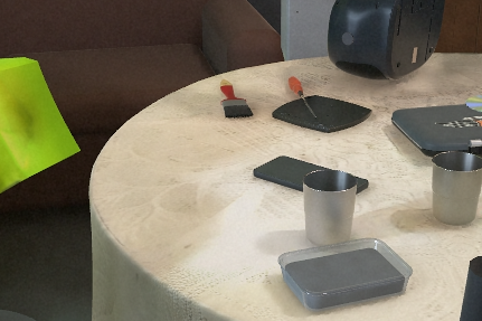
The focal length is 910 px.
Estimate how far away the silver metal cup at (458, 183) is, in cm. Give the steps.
Physical size ≈ 10.2 cm
Opposite edges: (458, 152), (458, 225)
Size in the image = 225 - 152 = 73 px
Depth = focal length * physical size / size in the image = 910 * 10.2 / 73 = 127.2 cm
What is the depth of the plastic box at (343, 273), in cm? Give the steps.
Physical size ≈ 14.1 cm
Opposite edges: (287, 285), (404, 261)
Size in the image = sqrt((404 - 287)^2 + (285 - 261)^2) = 119 px
Depth = focal length * physical size / size in the image = 910 * 14.1 / 119 = 107.8 cm
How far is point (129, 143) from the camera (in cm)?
148.3
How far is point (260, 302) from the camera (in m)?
1.036
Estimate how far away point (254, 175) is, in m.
1.357
